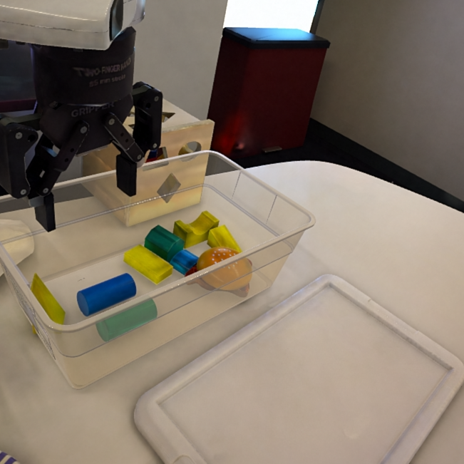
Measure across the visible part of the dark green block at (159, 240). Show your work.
Physical size ≈ 4.6 cm
Edge pixels: (148, 233), (178, 252)
Size in pixels = sqrt((178 - 148)^2 + (252 - 233)^2) = 36 px
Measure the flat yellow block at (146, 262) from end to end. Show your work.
Physical size ≈ 6.2 cm
Edge pixels: (128, 250), (167, 276)
Size in pixels = sqrt((167 - 128)^2 + (276 - 250)^2) = 47 px
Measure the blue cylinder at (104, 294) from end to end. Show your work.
Physical size ≈ 6.6 cm
Edge pixels: (78, 305), (135, 282)
Size in pixels = sqrt((135 - 78)^2 + (305 - 282)^2) = 61 px
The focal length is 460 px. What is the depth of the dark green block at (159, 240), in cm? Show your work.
Depth = focal length * physical size / size in pixels = 460 * 4.6 / 36 = 58.8 cm
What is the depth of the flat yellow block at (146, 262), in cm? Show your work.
Depth = focal length * physical size / size in pixels = 460 * 6.2 / 47 = 60.7 cm
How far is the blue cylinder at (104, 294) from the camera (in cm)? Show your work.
Depth = focal length * physical size / size in pixels = 460 * 6.6 / 61 = 49.8 cm
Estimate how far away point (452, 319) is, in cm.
60.4
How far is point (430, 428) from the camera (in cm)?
44.8
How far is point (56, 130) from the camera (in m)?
0.344
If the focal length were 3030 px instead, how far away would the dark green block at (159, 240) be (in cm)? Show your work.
Depth = focal length * physical size / size in pixels = 3030 * 4.6 / 36 = 387.2 cm
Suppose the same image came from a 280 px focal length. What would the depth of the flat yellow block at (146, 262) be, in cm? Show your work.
Depth = focal length * physical size / size in pixels = 280 * 6.2 / 47 = 36.9 cm
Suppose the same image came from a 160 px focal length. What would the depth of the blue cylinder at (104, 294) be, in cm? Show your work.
Depth = focal length * physical size / size in pixels = 160 * 6.6 / 61 = 17.3 cm
